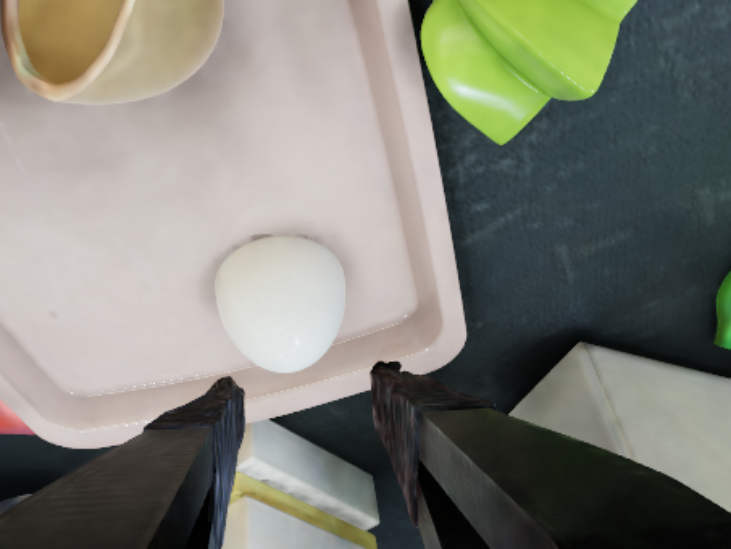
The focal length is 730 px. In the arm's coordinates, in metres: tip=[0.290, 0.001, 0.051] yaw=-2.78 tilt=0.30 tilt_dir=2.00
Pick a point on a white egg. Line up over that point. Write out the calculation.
White egg: at (273, 283)
Where the gripper would land: (286, 183)
Offset right in the picture ≈ -0.006 m
Offset up in the picture ≈ -0.021 m
Picture right, in the arm's axes = (cos(yaw), sin(yaw)) = (cos(-2.78), sin(-2.78)) = (-0.935, -0.354)
Picture up, in the arm's axes = (-sin(yaw), cos(yaw)) = (0.354, -0.935)
Move = offset right * picture right + offset up * picture up = -0.006 * (-0.935, -0.354) + (-0.021) * (0.354, -0.935) = (-0.002, 0.022) m
Target = tip + move = (0.290, 0.001) + (-0.002, 0.022) = (0.288, 0.023) m
Length of the move = sqrt((-0.002)^2 + 0.022^2) = 0.022 m
Already lined up (within 0.02 m)? 0.022 >= 0.02, so no
